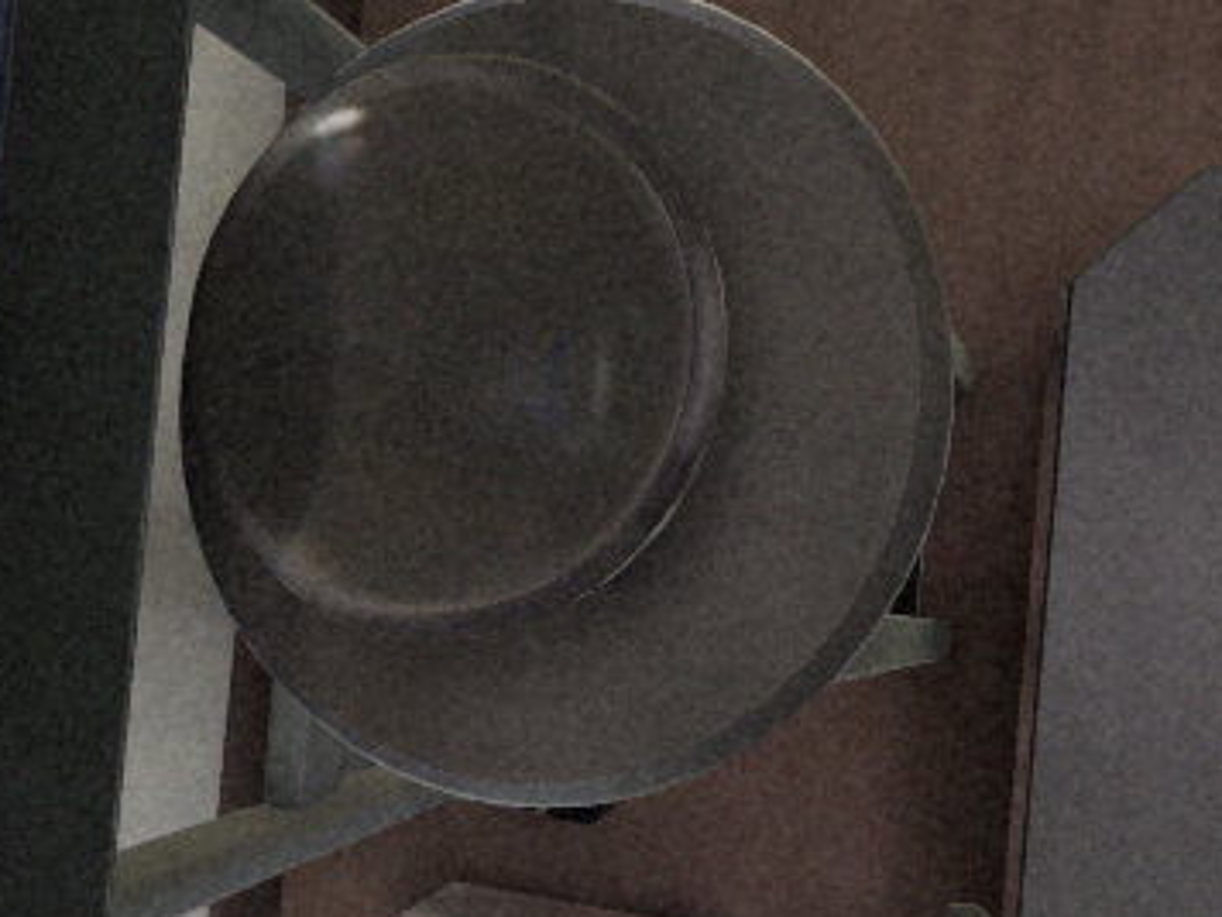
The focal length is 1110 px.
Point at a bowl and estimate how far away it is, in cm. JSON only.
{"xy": [523, 413], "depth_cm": 32.0}
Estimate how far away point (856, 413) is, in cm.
30.2
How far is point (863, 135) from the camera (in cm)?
30.5
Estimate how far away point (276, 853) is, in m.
0.675
